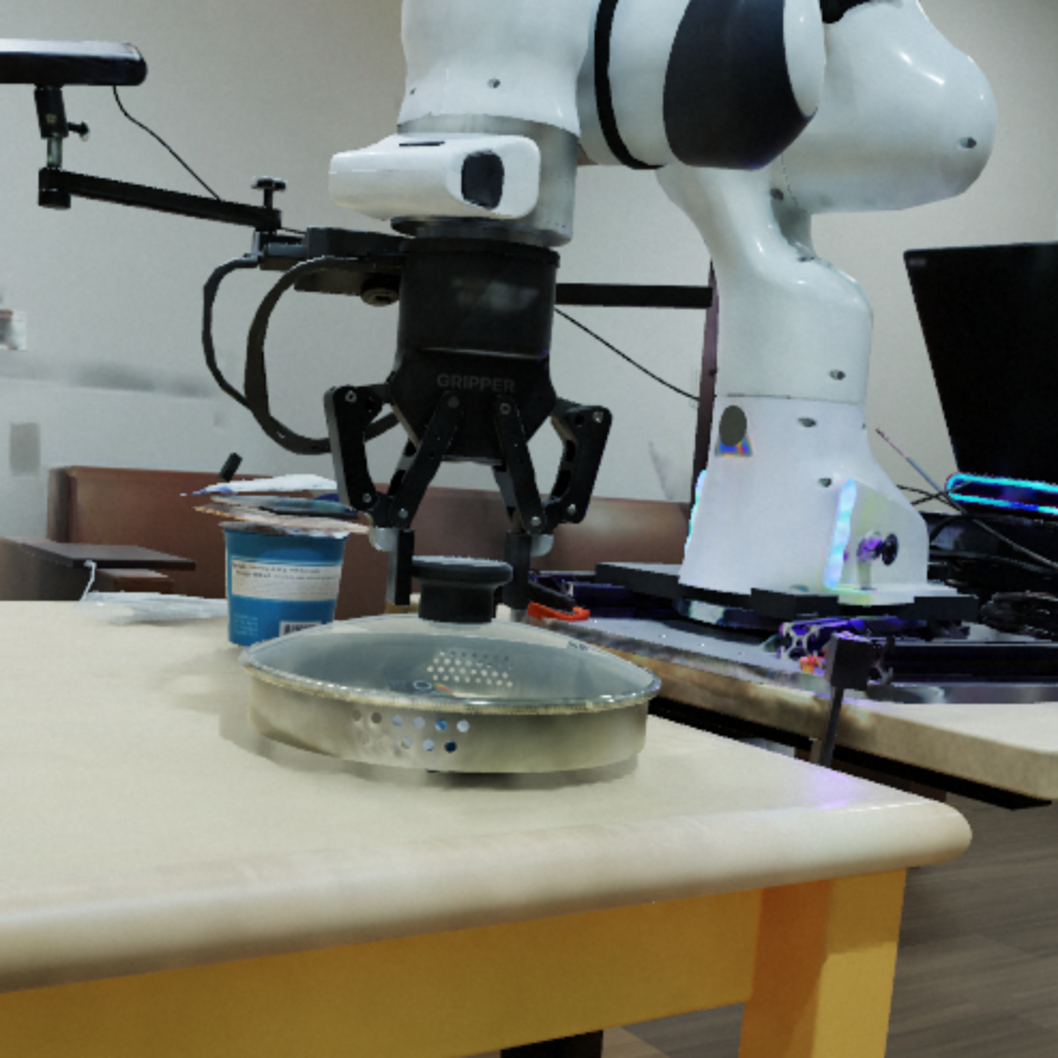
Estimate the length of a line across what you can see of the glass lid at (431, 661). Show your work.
True size ≈ 20.1 cm
Edges: (245, 649), (658, 677)
Size in the image = sqrt((658 - 245)^2 + (677 - 649)^2) = 414 px
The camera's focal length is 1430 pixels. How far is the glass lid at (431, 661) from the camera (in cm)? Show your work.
Depth = focal length * true size / size in the image = 1430 * 20.1 / 414 = 69.4 cm
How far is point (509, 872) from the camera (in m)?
0.526
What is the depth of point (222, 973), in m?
0.526
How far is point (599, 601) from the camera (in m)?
1.126
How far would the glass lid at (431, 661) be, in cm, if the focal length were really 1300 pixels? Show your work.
Depth = focal length * true size / size in the image = 1300 * 20.1 / 414 = 63.1 cm
